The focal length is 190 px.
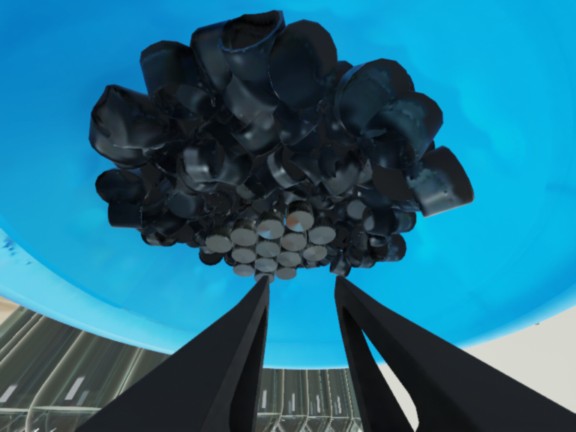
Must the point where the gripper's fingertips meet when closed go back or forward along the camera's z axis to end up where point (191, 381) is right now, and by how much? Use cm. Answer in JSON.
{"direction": "back", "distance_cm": 6.6}

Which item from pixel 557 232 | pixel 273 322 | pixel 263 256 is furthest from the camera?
pixel 273 322

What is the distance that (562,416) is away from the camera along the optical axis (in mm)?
29

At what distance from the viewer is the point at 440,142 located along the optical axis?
0.119 m

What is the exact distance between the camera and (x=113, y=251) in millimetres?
170

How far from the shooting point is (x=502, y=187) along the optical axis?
0.097 metres

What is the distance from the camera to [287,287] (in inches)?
10.71

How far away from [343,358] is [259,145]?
236 millimetres

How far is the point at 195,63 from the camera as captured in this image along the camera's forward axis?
0.088 meters

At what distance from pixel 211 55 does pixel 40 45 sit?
0.059 m

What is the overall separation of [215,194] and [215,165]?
0.085 m

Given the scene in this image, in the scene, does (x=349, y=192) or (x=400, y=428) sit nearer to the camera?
(x=400, y=428)

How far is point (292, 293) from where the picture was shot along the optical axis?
26.6 centimetres

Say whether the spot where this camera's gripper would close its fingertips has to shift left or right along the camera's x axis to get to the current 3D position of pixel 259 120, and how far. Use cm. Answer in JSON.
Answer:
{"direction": "left", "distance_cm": 2.3}

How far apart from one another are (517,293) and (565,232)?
5.0 cm

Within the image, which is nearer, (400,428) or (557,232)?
(400,428)

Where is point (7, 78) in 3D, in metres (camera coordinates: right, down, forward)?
(-0.106, -0.052, 0.071)

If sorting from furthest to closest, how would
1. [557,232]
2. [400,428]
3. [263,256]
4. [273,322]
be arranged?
[273,322] → [263,256] → [557,232] → [400,428]

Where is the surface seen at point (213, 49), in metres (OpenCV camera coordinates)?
(-0.034, -0.075, 0.084)

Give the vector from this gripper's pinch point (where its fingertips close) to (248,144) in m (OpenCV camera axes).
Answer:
(-0.030, -0.079, 0.006)

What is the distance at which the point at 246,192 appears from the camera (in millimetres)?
179

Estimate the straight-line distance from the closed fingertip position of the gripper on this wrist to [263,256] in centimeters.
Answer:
12.0

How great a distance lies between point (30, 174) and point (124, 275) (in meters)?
0.110

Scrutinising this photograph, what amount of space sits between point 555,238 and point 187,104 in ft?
0.643

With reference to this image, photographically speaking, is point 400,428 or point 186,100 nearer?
point 400,428

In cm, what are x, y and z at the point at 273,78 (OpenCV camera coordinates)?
(-0.6, -5.9, 8.0)

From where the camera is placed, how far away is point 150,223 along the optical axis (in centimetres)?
17.0
